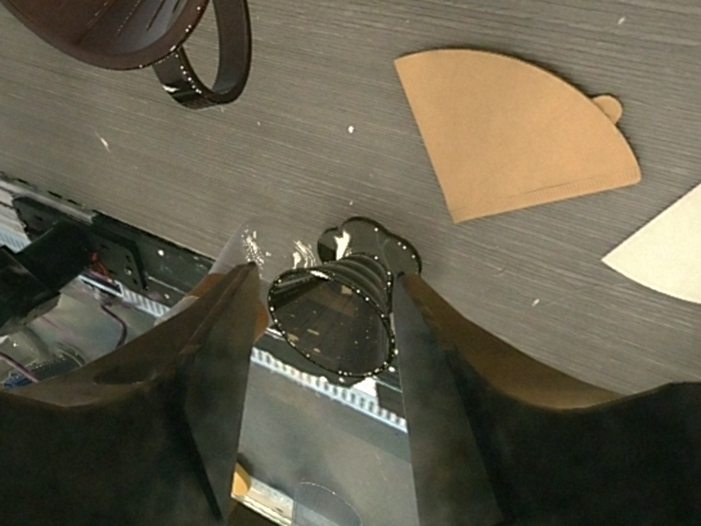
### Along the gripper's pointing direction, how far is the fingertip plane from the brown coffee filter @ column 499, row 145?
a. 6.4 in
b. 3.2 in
a.

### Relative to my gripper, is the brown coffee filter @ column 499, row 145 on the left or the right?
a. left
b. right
b.

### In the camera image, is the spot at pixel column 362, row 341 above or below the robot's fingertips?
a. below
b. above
a.

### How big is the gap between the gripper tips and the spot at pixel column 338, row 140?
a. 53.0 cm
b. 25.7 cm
b.

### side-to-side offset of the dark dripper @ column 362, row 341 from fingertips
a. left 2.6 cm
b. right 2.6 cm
b.

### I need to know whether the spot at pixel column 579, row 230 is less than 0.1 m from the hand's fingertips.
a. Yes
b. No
b.

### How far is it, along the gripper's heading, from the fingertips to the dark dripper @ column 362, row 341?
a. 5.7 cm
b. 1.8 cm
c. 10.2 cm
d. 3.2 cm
c.

